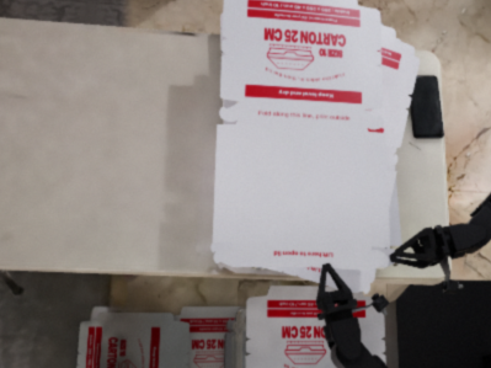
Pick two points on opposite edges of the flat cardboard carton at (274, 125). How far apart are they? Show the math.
Actual size ~ 33.3 cm
Edge pixels: (216, 124), (371, 129)
Apparent size = sqrt((371 - 216)**2 + (129 - 124)**2) = 155 px
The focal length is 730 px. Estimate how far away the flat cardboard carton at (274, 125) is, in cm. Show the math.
Distance from the camera = focal length * actual size / apparent size = 730 * 33.3 / 155 = 156.8 cm
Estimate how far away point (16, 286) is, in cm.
215.7
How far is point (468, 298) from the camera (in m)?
2.246
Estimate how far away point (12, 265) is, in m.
1.565
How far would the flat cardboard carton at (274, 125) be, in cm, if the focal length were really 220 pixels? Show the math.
Distance from the camera = focal length * actual size / apparent size = 220 * 33.3 / 155 = 47.3 cm
